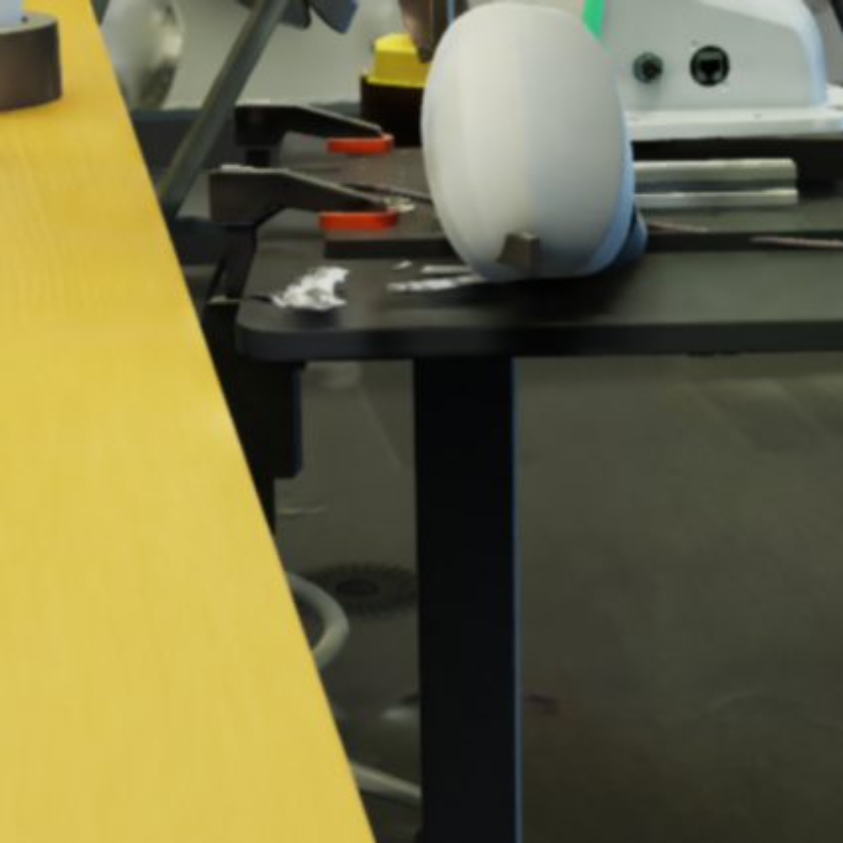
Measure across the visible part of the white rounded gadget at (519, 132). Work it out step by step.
True span: about 10.1 cm
Edges: (422, 149), (624, 115)
Span in the image = sqrt((624 - 422)^2 + (149 - 115)^2) = 205 px
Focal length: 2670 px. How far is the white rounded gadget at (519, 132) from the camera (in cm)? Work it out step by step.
Distance from the camera = focal length * true span / span in the image = 2670 * 10.1 / 205 = 131.5 cm
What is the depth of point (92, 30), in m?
1.96
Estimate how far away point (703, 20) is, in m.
1.54
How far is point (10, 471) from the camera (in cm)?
94.7
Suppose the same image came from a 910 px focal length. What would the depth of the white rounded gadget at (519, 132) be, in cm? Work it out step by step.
Distance from the camera = focal length * true span / span in the image = 910 * 10.1 / 205 = 44.8 cm
